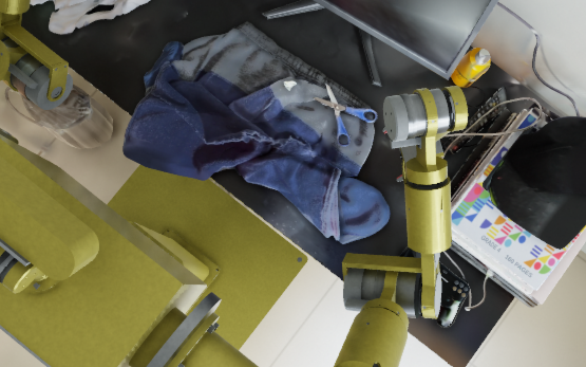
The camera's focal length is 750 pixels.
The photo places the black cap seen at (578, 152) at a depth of four feet.
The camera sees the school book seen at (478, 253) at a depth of five feet.
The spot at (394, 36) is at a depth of five feet.
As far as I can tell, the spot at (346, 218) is five feet from the camera.
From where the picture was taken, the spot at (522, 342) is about seven feet away.
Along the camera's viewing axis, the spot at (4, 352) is seven feet out.
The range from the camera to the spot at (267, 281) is six feet.
